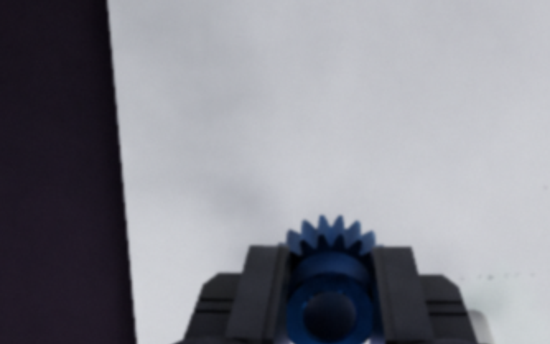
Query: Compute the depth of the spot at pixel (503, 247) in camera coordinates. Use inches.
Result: 7.7 in.
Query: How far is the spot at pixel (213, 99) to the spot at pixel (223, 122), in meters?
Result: 0.005 m.
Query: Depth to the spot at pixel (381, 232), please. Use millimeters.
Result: 197 mm.
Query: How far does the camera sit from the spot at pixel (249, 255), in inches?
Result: 5.9 in.
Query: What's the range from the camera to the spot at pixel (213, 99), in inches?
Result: 7.5 in.
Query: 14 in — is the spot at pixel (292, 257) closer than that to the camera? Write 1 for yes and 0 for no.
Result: 1
